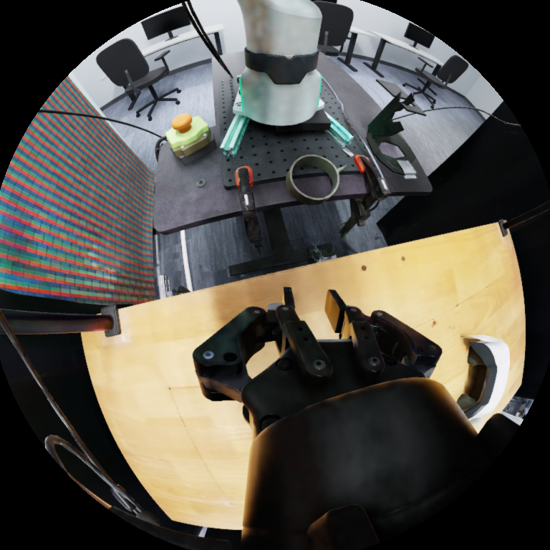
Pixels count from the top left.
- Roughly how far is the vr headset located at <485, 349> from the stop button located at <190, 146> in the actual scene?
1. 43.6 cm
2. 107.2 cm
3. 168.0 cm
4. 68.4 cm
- 4. 68.4 cm
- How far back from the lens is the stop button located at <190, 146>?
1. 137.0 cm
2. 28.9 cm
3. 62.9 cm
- 2. 28.9 cm
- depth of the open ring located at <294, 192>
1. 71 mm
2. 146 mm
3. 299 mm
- 3. 299 mm
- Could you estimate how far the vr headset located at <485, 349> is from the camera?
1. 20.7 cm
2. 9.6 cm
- 1. 20.7 cm
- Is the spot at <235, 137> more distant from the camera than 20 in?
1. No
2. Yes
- 1. No
